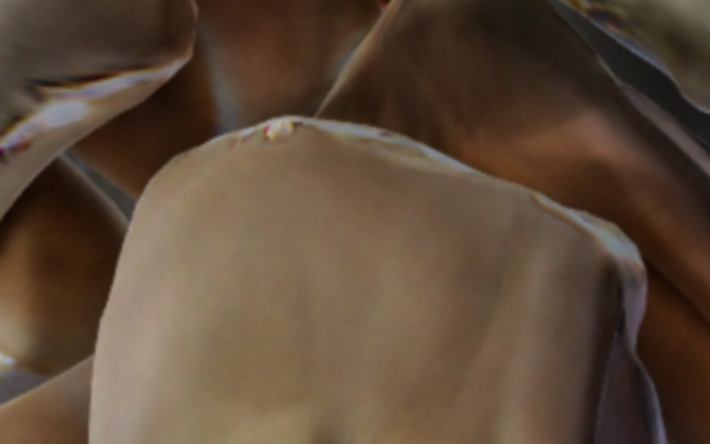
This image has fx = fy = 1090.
Q1. At what distance from the camera does the spot at (615, 83) appear?
A1. It's roughly 145 millimeters from the lens.

Q2. Estimate how far from the lens the spot at (129, 3) is.
A2. That's 129 millimeters.

Q3. How far off is the spot at (134, 223) from whoever took this picture?
A3. Approximately 129 millimeters.

Q4. Along the viewing direction, how far away is the spot at (480, 143)?
A4. 139 millimeters from the camera.

Q5. So how far away from us is the spot at (260, 163) in this picture?
A5. Maybe 118 millimeters.

Q6. What depth would a depth sensor at the camera report for the spot at (105, 318)?
A6. The camera is 125 millimeters from the spot at (105, 318).

Q7. For this image, determine the depth of the spot at (163, 16).
A7. 132 millimeters, roughly.

